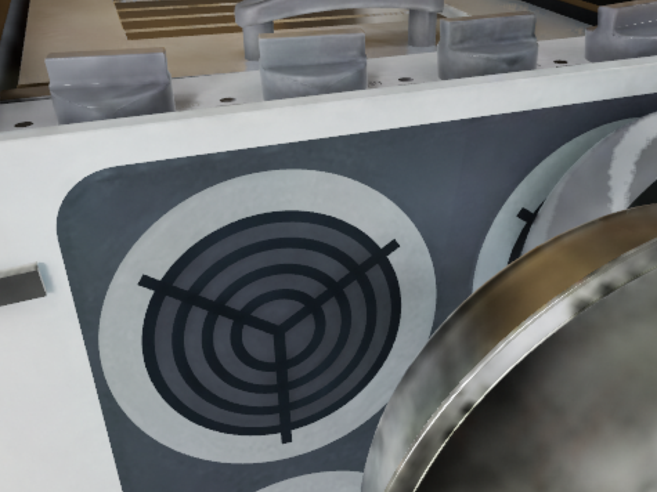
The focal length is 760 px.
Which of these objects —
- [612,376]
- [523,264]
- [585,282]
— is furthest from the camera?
[612,376]

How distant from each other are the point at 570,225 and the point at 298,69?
4.34 inches

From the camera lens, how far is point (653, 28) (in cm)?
31.4

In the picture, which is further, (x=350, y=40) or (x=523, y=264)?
(x=350, y=40)

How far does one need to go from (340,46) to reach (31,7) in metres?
0.258

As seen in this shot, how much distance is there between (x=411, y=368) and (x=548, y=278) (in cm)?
2.7

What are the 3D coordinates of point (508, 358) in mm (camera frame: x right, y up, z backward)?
(23, -15, -97)

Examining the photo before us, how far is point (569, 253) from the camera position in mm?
111

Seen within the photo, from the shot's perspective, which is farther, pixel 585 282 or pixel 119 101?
pixel 119 101

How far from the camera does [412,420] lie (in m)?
0.111

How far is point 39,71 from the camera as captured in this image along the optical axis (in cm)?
33.3

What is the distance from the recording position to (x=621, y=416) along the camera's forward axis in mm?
148

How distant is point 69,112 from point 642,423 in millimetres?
197

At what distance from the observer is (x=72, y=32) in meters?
0.399

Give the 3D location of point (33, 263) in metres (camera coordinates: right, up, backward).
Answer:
(-0.085, -0.005, -0.226)

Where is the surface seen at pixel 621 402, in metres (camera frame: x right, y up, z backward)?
(0.058, -0.031, -0.146)

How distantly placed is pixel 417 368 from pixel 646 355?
53mm

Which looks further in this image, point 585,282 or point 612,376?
point 612,376

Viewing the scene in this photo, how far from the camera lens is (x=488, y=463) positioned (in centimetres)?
14.1

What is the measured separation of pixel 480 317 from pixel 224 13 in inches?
15.94

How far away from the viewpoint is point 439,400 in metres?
0.106

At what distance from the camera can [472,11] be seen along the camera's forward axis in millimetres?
440

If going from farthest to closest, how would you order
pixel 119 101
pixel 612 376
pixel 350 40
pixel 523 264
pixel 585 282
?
pixel 350 40
pixel 119 101
pixel 612 376
pixel 523 264
pixel 585 282
